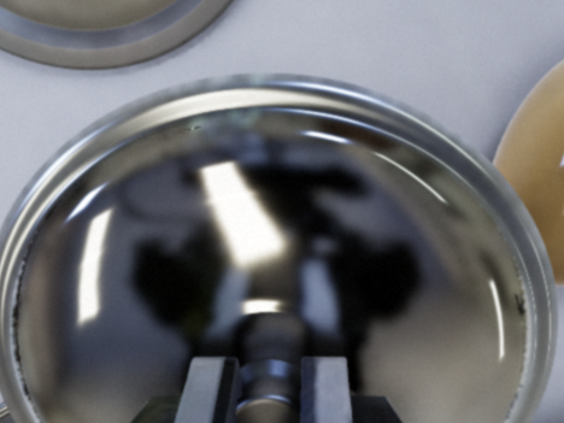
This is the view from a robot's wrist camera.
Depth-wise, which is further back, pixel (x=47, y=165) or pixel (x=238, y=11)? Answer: pixel (x=238, y=11)
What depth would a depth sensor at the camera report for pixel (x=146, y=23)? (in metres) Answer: 0.184
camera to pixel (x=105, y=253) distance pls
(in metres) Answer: 0.102
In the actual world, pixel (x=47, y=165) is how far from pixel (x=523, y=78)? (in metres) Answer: 0.131
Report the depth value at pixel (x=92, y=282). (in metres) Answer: 0.104
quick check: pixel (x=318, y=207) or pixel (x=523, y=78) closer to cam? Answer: pixel (x=318, y=207)
